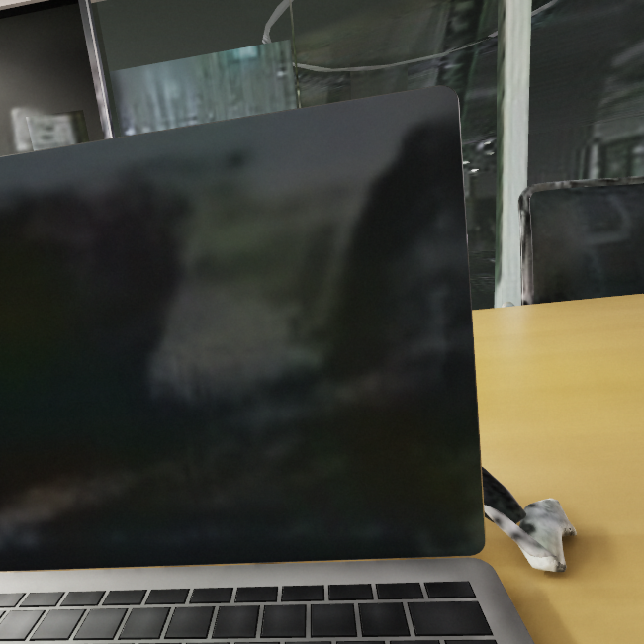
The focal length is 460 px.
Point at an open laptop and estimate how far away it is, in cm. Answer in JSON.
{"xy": [225, 255], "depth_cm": 21.4}
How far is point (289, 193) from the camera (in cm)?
20.7
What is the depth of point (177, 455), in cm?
22.7
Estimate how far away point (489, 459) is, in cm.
32.3
